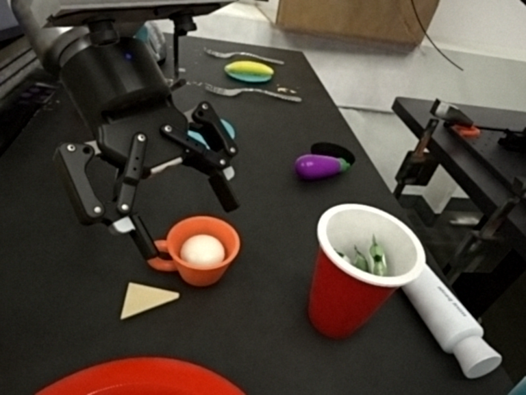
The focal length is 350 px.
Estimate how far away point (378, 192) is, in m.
0.49
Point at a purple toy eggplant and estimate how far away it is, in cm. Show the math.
Pixel: (302, 164)
Edges: (322, 155), (322, 176)
Size in pixels = 176 - 155 = 21 px
Real size ≈ 2.8 cm
Distance from the camera = focal length * real size / size in pixels = 350 * 2.8 / 21 = 46.7 cm
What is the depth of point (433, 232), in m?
1.65
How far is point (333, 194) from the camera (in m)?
0.47
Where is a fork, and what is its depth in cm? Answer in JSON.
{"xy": [228, 91], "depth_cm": 66.1}
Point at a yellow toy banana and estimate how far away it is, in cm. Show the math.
Pixel: (256, 68)
Edges: (229, 65), (272, 70)
Size in pixels = sqrt((272 - 229)^2 + (70 - 65)^2) = 43 px
Real size ≈ 9.1 cm
Distance from the camera = focal length * real size / size in pixels = 350 * 9.1 / 43 = 74.1 cm
